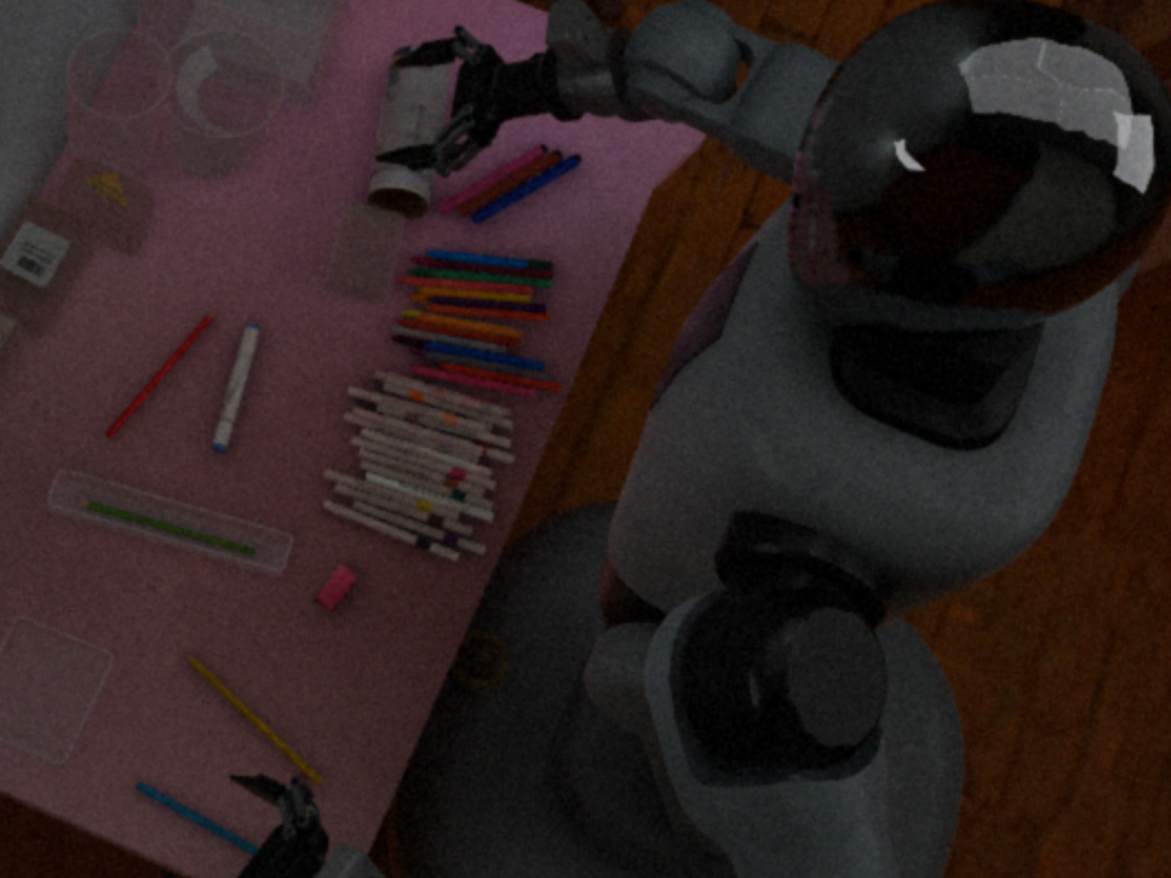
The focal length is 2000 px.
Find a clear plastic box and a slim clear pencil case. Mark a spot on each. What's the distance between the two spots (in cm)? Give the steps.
Clear plastic box: at (23, 710), depth ≈ 174.9 cm
Slim clear pencil case: at (143, 504), depth ≈ 183.1 cm
Gap in the image plane ≈ 20.1 cm
Depth gap = 183.1 - 174.9 = 8.2 cm
Straight-line distance = √(gap in the image plane² + depth gap²) = √(20.1² + 8.2²) = 21.7 cm
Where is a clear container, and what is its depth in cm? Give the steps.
Pixel: (211, 138)
Edges: (215, 179), (231, 29)
Size in pixels = √((231 - 215)² + (179 - 29)²) = 151 px
True size ≈ 14.8 cm
Distance from the camera = focal length · true size / size in pixels = 2000 · 14.8 / 151 = 196.0 cm
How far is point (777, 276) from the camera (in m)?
1.159
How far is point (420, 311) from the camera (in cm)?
192.3
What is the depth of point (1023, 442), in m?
1.119
